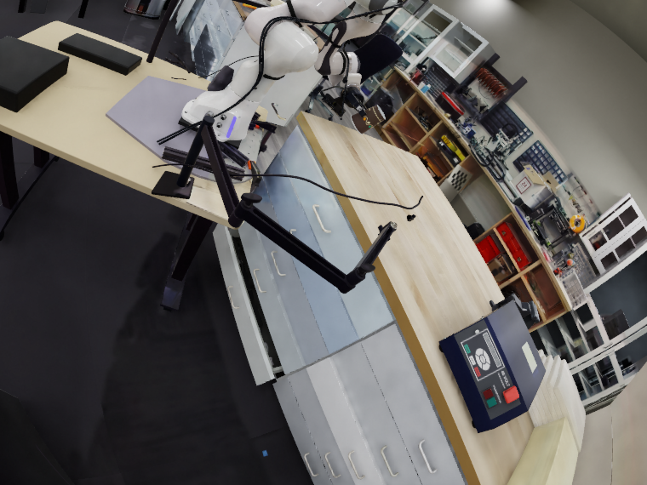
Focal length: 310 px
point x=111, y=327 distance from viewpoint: 102.2 cm
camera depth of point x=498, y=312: 73.8 cm
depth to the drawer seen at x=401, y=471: 71.4 cm
